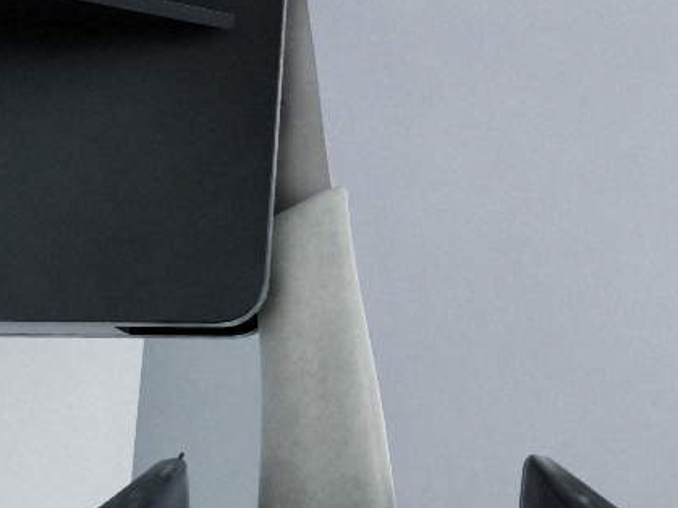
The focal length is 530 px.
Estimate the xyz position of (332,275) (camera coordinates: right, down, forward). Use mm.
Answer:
(-1, 5, 119)

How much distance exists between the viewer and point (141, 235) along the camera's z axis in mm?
120

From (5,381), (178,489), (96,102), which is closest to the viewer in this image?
(178,489)

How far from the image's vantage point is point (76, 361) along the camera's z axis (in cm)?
28.3

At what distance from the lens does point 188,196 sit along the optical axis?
0.12 metres

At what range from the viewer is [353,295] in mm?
119

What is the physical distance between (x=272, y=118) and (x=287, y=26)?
0.126 feet

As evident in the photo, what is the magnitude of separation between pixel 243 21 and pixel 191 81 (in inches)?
0.86

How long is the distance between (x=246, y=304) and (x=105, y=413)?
0.816 ft

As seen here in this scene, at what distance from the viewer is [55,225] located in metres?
0.12

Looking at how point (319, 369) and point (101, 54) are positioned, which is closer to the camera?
point (319, 369)

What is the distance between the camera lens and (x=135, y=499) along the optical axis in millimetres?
95

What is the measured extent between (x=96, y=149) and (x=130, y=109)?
13mm

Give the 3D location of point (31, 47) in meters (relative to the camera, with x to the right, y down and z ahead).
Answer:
(-0.078, -0.052, 0.137)

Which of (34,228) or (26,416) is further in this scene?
(26,416)

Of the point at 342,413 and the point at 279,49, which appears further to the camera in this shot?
the point at 279,49

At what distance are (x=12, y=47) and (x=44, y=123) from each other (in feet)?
0.08

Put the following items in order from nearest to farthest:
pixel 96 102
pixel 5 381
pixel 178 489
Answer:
pixel 178 489 → pixel 96 102 → pixel 5 381

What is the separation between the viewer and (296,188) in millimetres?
133

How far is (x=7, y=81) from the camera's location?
13.4cm

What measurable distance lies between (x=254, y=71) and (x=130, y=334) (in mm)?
71

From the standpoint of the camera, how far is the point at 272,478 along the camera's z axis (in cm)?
10.5

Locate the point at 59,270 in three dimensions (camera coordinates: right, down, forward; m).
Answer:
(-0.060, 0.004, 0.117)
